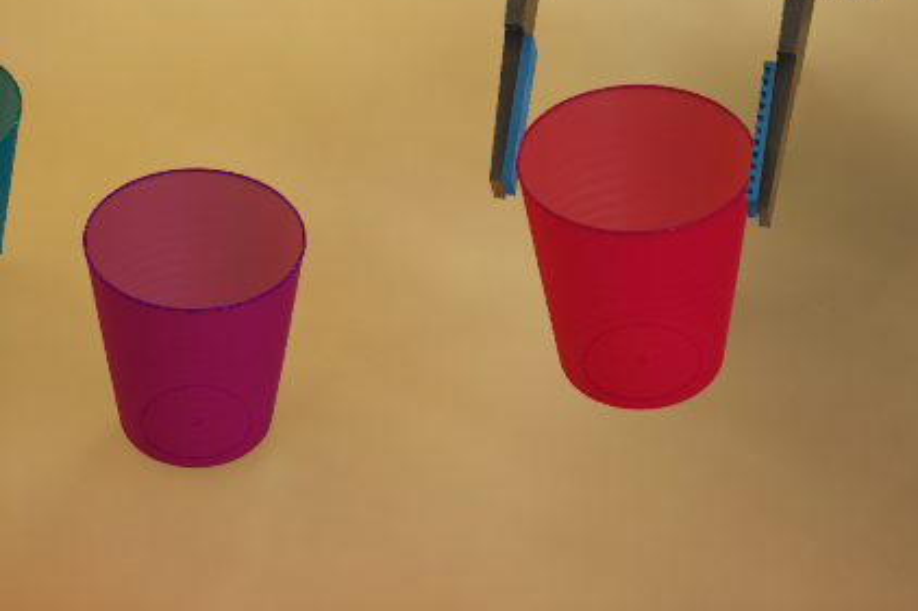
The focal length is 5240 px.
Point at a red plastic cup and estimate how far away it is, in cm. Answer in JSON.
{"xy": [642, 331], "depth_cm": 162.0}
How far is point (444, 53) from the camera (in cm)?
197.6
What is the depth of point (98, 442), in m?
1.798
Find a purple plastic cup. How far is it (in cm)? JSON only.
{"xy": [170, 312], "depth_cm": 172.8}
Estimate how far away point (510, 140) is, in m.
1.615
